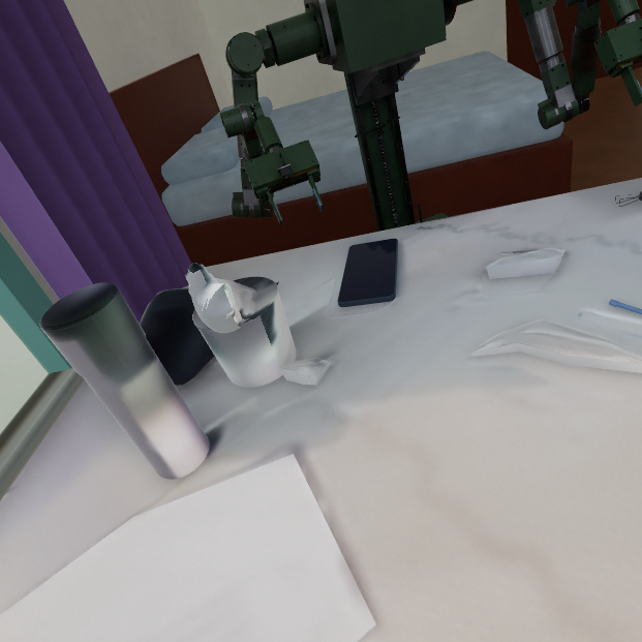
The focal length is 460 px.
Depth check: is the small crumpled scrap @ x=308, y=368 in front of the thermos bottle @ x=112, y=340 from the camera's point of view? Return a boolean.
False
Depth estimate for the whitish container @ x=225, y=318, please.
435 mm.
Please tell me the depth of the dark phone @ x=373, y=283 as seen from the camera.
652 mm.
